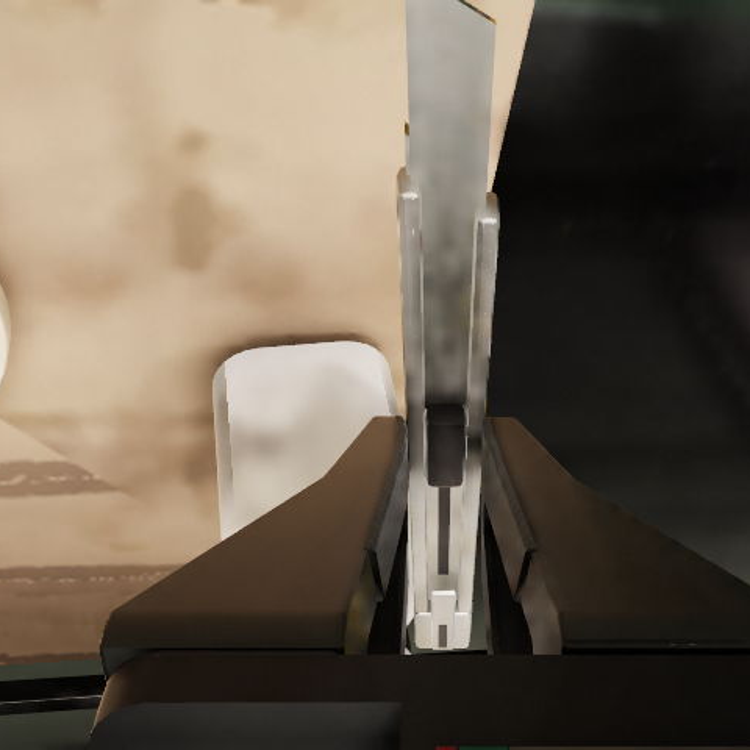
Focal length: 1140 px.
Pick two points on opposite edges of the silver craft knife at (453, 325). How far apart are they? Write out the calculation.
Real span: about 1.1 cm
Opposite edges: (401, 325), (492, 325)
Apparent span = 492 - 401 = 91 px
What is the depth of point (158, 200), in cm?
32.4
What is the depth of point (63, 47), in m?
0.288
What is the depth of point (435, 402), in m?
0.162
